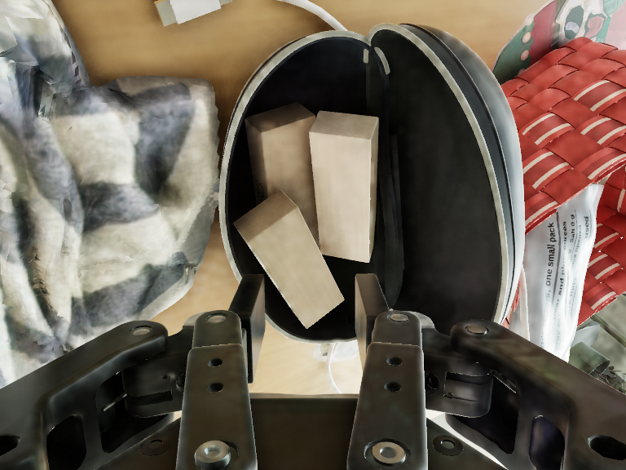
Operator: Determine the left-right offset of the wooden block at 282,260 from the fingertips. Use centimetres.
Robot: 1.2 cm left.
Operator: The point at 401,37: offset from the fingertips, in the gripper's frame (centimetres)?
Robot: 3.4 cm right, 9.0 cm up, 2.9 cm forward.
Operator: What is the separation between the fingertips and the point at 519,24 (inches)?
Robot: ~7.1 in.
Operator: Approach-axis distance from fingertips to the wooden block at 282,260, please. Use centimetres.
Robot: ~3.7 cm.
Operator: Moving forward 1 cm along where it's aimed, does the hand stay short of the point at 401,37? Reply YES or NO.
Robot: YES.
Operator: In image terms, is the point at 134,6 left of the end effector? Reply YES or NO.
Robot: YES.
